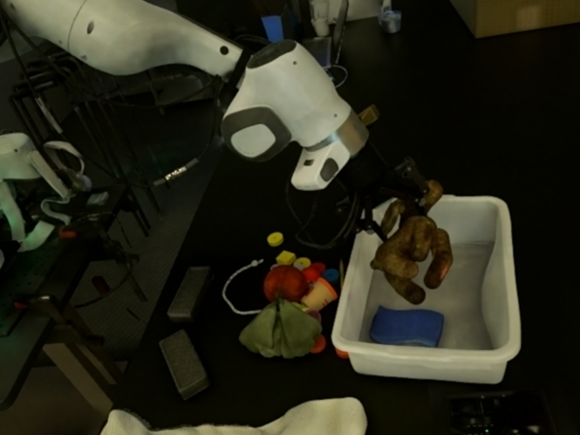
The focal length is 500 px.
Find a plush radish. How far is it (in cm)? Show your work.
Location: (287, 340)
Edges: (270, 357), (305, 278)
Apparent size = sqrt((305 - 270)**2 + (357 - 278)**2) = 86 px
True size ~ 15.2 cm
Depth = focal length * true size / apparent size = 500 * 15.2 / 86 = 88.4 cm
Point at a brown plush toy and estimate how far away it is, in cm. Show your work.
Location: (419, 239)
Edges: (386, 278), (434, 221)
Apparent size = sqrt((434 - 386)**2 + (278 - 221)**2) = 75 px
True size ~ 11.5 cm
Depth = focal length * true size / apparent size = 500 * 11.5 / 75 = 76.7 cm
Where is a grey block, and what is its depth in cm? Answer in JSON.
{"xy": [188, 380], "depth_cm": 82.6}
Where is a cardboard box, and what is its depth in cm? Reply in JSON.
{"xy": [488, 0], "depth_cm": 169.3}
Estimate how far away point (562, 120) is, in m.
1.27
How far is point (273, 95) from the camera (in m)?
0.65
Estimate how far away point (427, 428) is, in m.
0.72
